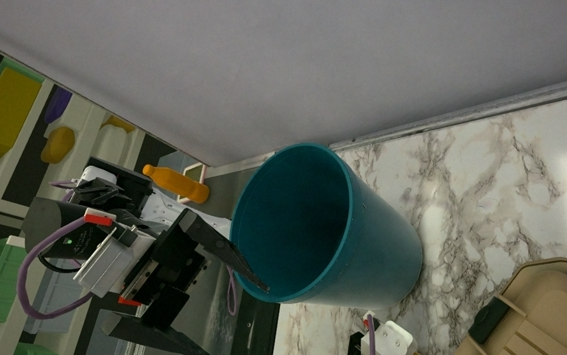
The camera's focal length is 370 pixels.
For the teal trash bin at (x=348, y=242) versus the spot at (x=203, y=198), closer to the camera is the teal trash bin at (x=348, y=242).
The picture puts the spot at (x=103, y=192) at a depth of 45cm.
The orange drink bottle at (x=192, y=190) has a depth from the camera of 117cm.
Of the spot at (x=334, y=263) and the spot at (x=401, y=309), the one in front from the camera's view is the spot at (x=334, y=263).
